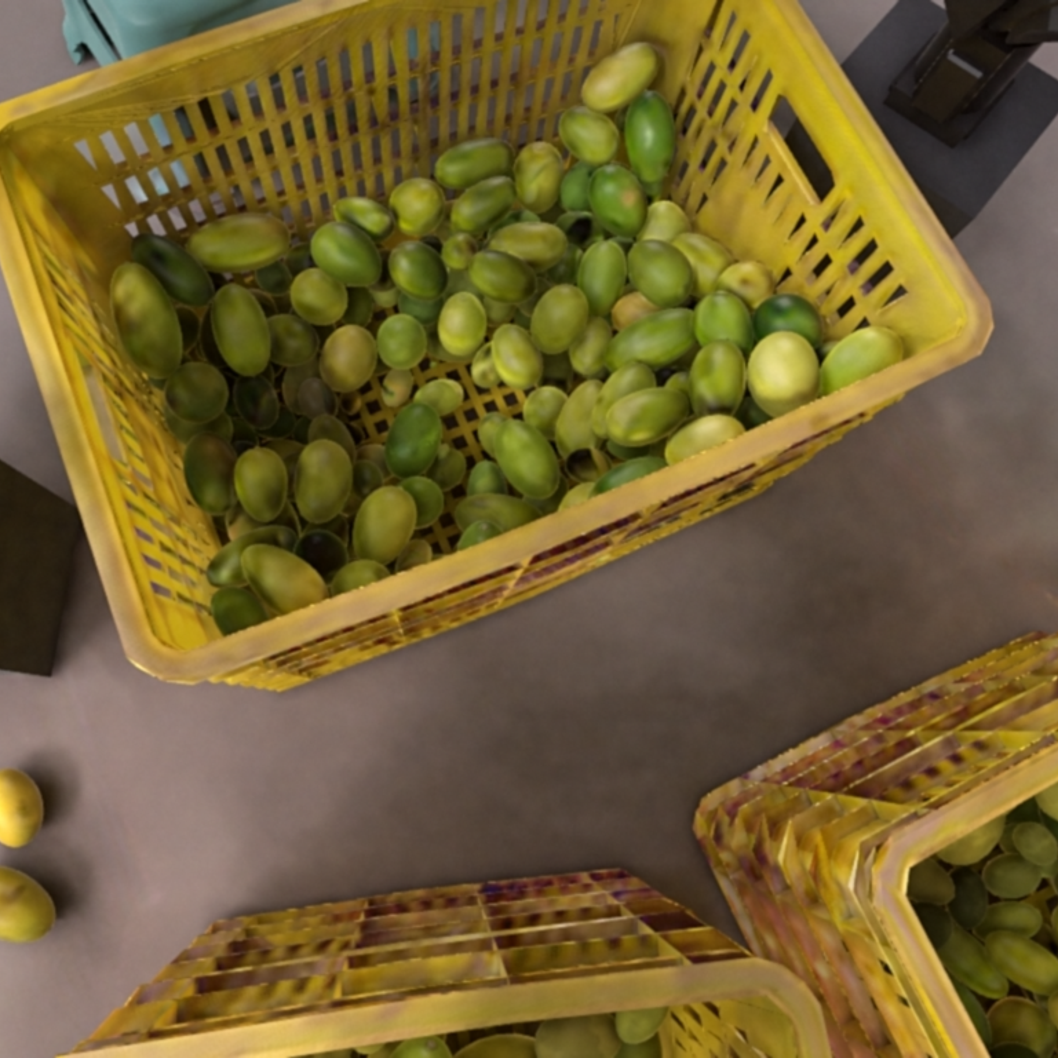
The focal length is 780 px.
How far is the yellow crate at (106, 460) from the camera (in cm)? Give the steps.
Actual size ≈ 49.1 cm
Opposite edges: (54, 428), (882, 134)
Size in the image = √((882 − 54)² + (428 − 134)²) = 879 px
Depth = focal length × actual size / size in the image = 780 × 49.1 / 879 = 43.6 cm
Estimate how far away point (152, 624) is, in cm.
37.9
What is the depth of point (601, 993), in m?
0.34
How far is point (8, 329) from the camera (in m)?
0.71
